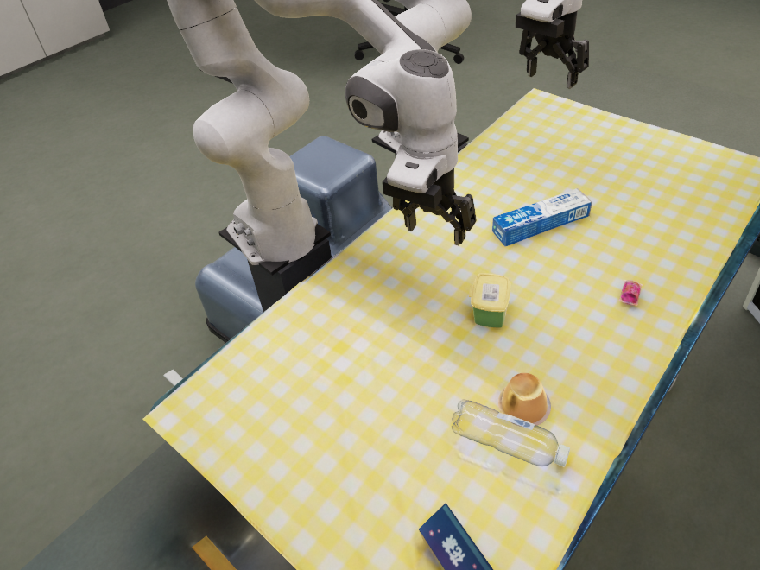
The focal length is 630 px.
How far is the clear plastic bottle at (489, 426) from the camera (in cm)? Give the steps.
True span: about 16.6 cm
Edge pixels: (454, 412), (555, 453)
Span in the image = sqrt((555 - 454)^2 + (453 - 412)^2) = 109 px
Distance = focal length * true span / span in the image = 630 * 16.6 / 109 = 95.9 cm
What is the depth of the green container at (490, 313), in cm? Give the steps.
True span: about 10.3 cm
Edge pixels: (484, 326), (492, 273)
Span in the image = sqrt((492 - 484)^2 + (326 - 273)^2) = 54 px
Distance = focal length * true span / span in the image = 630 * 10.3 / 54 = 120.2 cm
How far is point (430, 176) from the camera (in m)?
0.940
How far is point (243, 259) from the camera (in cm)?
192.5
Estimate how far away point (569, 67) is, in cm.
126.2
